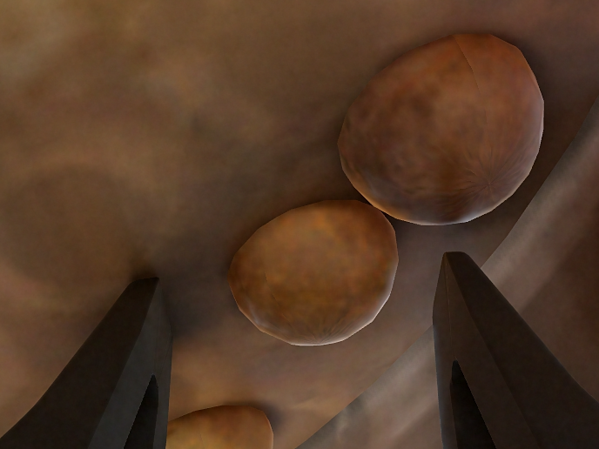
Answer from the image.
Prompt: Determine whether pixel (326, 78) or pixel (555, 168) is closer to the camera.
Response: pixel (326, 78)

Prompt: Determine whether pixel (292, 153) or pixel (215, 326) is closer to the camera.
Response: pixel (292, 153)

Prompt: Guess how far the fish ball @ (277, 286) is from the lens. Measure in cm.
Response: 10.4

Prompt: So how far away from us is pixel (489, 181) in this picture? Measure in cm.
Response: 9.1

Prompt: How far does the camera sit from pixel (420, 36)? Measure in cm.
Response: 8.9

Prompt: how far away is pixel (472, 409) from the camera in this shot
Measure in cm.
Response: 10.2

